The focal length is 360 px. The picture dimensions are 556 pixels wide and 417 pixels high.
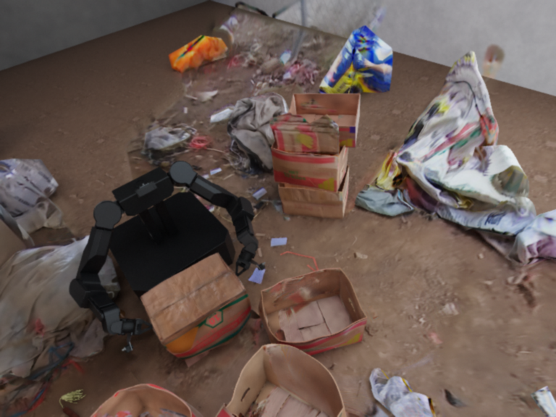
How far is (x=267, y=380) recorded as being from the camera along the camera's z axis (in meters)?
1.689

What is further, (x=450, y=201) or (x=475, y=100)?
(x=475, y=100)

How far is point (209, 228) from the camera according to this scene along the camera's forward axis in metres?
2.133

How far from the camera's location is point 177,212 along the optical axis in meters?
2.272

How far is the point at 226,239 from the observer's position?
6.823 ft

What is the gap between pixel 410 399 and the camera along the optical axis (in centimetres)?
152.3

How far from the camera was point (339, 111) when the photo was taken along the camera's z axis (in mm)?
2238

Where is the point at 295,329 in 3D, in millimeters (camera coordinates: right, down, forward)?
(92, 628, 1841)

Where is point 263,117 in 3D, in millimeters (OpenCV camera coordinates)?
(-106, -685, 2680)

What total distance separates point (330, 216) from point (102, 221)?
1374 millimetres

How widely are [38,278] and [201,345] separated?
1073 millimetres

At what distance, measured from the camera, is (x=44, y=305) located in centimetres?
194.6

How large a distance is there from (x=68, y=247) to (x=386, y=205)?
2.015m

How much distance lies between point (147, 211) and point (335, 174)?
108.2 centimetres

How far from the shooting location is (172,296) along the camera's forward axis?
5.614 ft

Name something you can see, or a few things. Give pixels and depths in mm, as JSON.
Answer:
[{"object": "brown cardboard box", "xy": [300, 296], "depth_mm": 1889}, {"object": "crumpled white plastic wrapper", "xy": [394, 398], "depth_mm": 1540}]

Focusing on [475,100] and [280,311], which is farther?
[475,100]

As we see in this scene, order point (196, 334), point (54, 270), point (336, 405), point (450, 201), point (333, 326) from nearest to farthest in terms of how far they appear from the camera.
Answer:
point (336, 405)
point (196, 334)
point (333, 326)
point (54, 270)
point (450, 201)
